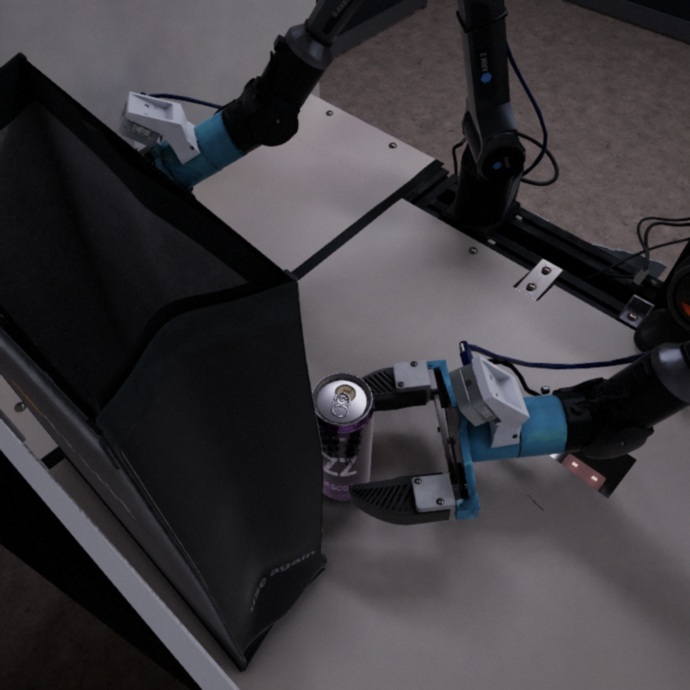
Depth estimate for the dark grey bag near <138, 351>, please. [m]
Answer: ~0.265 meters
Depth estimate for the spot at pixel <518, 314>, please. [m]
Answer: ~0.789 meters
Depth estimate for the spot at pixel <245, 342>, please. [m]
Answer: ~0.300 meters
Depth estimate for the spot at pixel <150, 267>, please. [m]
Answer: ~0.420 meters
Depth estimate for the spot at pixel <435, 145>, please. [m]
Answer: ~2.330 meters
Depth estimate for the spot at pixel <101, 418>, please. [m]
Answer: ~0.240 meters
